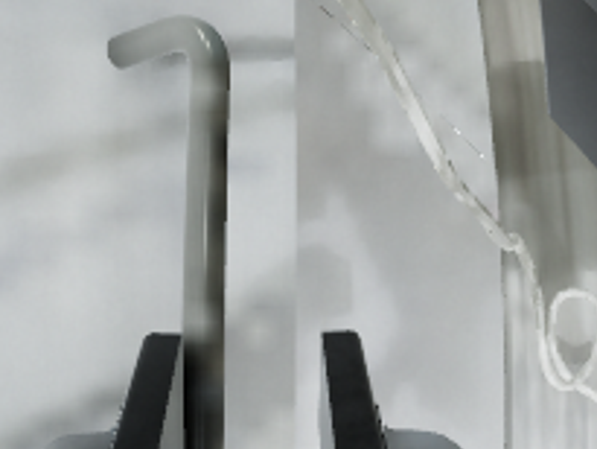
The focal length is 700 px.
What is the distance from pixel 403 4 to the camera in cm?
55.2

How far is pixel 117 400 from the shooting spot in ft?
0.449

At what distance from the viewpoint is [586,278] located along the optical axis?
738 millimetres

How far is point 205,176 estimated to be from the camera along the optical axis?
4.92 inches

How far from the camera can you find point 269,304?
0.190 m

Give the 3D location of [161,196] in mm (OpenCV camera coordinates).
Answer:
(-31, -6, 156)

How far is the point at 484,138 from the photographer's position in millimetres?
723

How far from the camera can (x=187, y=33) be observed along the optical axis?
13.3 centimetres

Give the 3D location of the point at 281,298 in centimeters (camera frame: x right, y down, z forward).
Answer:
(-0.5, 2.1, 19.5)

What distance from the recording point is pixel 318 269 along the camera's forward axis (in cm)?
37.5

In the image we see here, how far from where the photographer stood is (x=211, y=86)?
12.9cm

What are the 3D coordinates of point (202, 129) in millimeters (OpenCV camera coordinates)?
(-17, -17, 127)
